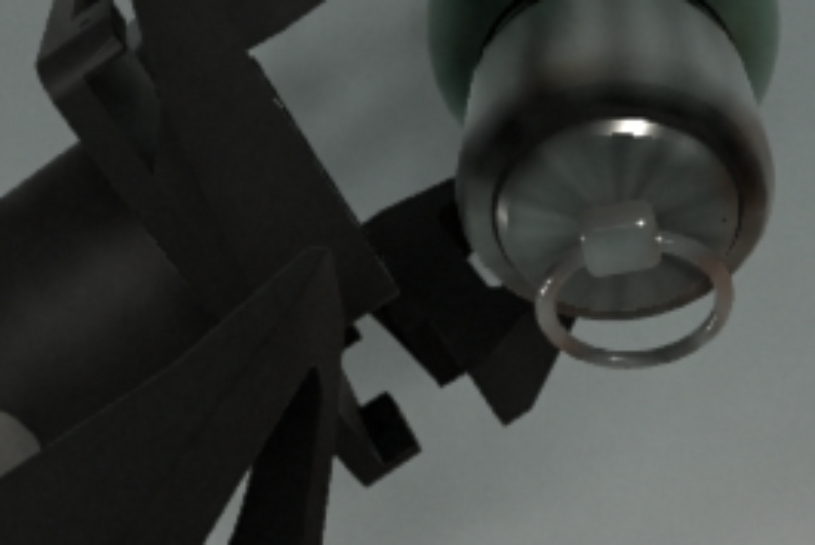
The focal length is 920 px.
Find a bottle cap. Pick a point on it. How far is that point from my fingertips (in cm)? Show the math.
Where the fingertips would meet: at (591, 285), depth ≈ 11.4 cm
Bottle cap: at (625, 189), depth ≈ 11.6 cm
Ahead = object depth - fingertip depth = 11.6 - 11.4 = 0.2 cm
Right of the fingertips ≈ 0.4 cm
Down from the fingertips ≈ -1.2 cm
Distance = sqrt(ahead^2 + right^2 + down^2) = sqrt(0.2^2 + 0.4^2 + (-1.2)^2) = 1.3 cm
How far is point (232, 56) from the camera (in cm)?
12.4
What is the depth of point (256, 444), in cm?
8.0
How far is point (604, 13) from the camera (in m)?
0.122
